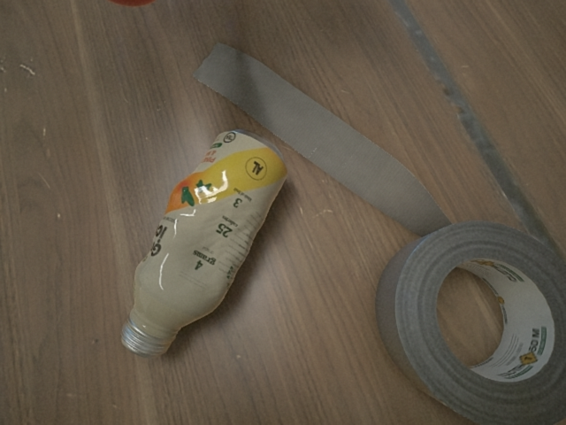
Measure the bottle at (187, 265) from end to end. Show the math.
Actual span ≈ 17.6 cm
Edges: (142, 356), (255, 132)
Apparent span = √((255 - 142)² + (356 - 132)²) = 251 px
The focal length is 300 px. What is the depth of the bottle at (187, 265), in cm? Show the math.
Depth = focal length × actual span / apparent span = 300 × 17.6 / 251 = 21.0 cm
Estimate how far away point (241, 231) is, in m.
0.222
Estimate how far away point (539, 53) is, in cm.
32.6
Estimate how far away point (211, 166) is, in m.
0.215
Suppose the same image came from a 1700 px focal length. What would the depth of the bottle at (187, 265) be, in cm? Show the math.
Depth = focal length × actual span / apparent span = 1700 × 17.6 / 251 = 119.2 cm
